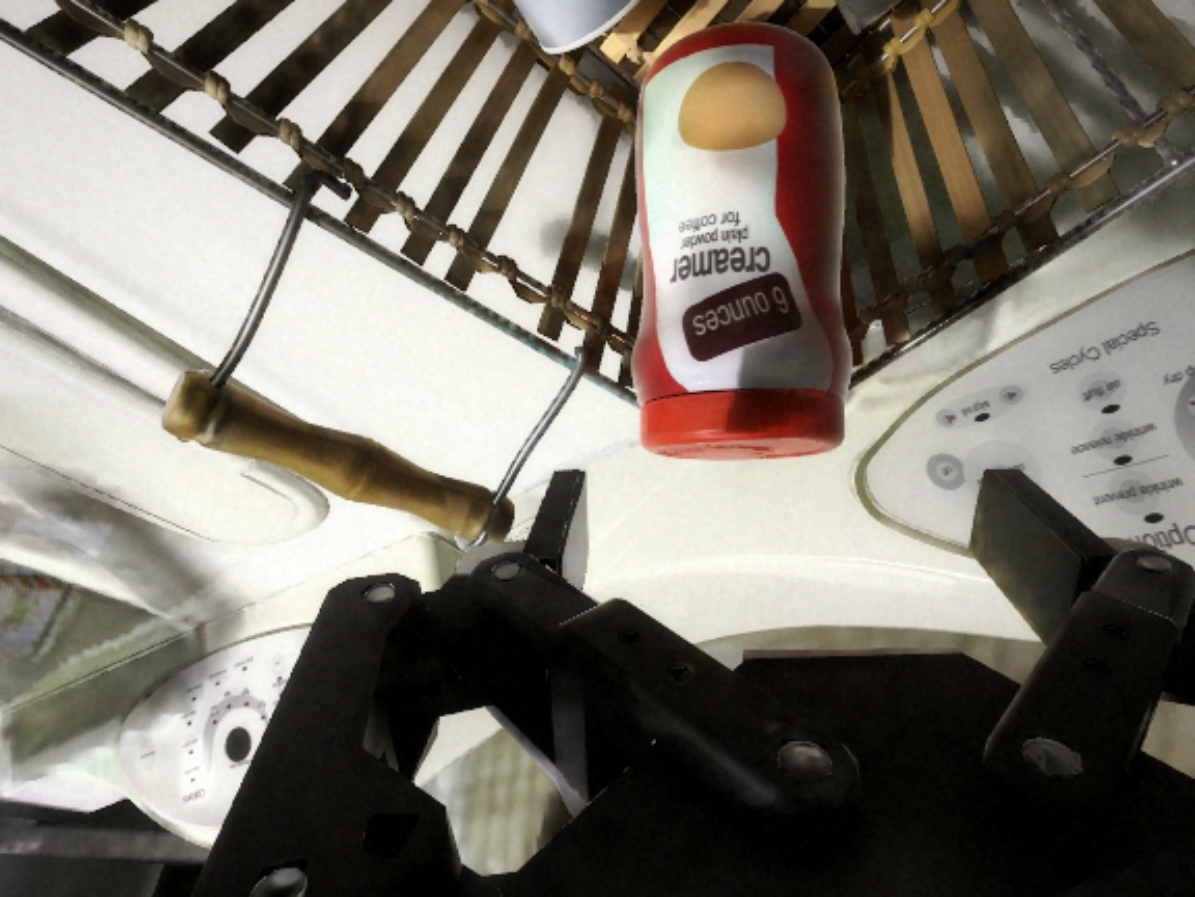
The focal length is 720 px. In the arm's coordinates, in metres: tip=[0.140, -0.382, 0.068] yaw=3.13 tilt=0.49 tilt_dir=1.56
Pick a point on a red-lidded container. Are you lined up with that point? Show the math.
Red-lidded container: at (766, 285)
Spot straight below the gripper: (755, 349)
Offset right in the image ≈ 0.004 m
Offset up in the image ≈ 0.008 m
Image right, in the arm's axes = (cos(yaw), sin(yaw)) = (cos(3.13), sin(3.13)) = (-1.000, 0.012)
Image up, in the arm's axes = (-sin(yaw), cos(yaw)) = (-0.012, -1.000)
Move = offset right × image right + offset up × image up = 0.004 × (-1.000, 0.012) + 0.008 × (-0.012, -1.000) = (-0.004, -0.008) m
New position = tip + move = (0.140, -0.382) + (-0.004, -0.008) = (0.136, -0.390) m
Length of the move = √((-0.004)² + (-0.008)²) = 0.009 m
Lined up (within 0.02 m)? 0.009 < 0.02, so yes
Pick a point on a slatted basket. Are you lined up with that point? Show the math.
Slatted basket: at (442, 503)
Spot straight below the gripper: (755, 349)
Offset right in the image ≈ -0.098 m
Offset up in the image ≈ -0.061 m
Image right, in the arm's axes = (cos(yaw), sin(yaw)) = (cos(3.13), sin(3.13)) = (-1.000, 0.012)
Image up, in the arm's axes = (-sin(yaw), cos(yaw)) = (-0.012, -1.000)
Move = offset right × image right + offset up × image up = -0.098 × (-1.000, 0.012) + (-0.061) × (-0.012, -1.000) = (0.099, 0.060) m
New position = tip + move = (0.140, -0.382) + (0.099, 0.060) = (0.239, -0.322) m
Length of the move = √(0.099² + 0.060²) = 0.116 m
Lined up (within 0.02 m)? 0.116 ≥ 0.02, so no
